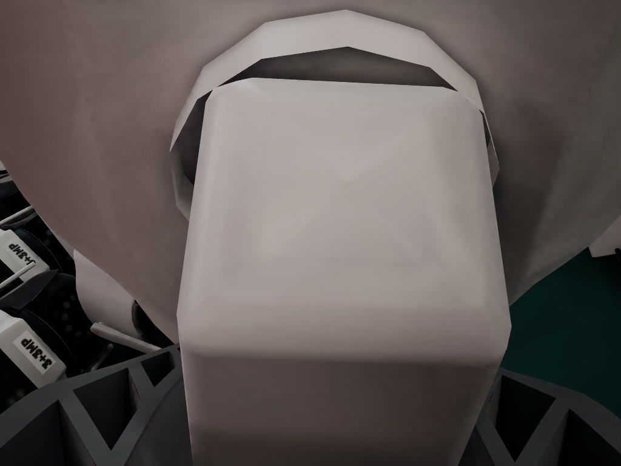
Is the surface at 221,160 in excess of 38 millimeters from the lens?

yes

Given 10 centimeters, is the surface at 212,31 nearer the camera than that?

yes

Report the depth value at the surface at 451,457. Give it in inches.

It's about 3 inches away.

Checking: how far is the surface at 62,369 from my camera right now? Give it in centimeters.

Its depth is about 57 centimeters.

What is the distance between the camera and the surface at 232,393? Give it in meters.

That's 0.06 meters.

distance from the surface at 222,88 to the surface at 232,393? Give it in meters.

Just about 0.03 meters.

